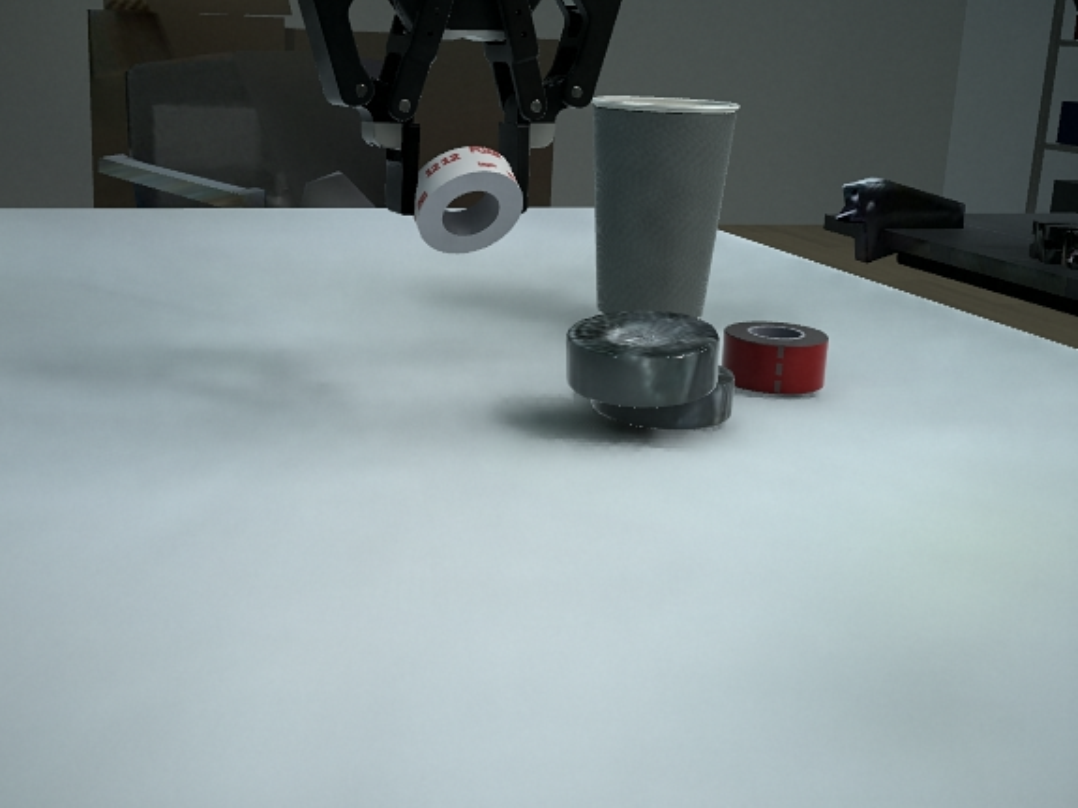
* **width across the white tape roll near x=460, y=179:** 45mm.
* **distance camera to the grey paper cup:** 737mm.
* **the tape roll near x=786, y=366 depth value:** 651mm.
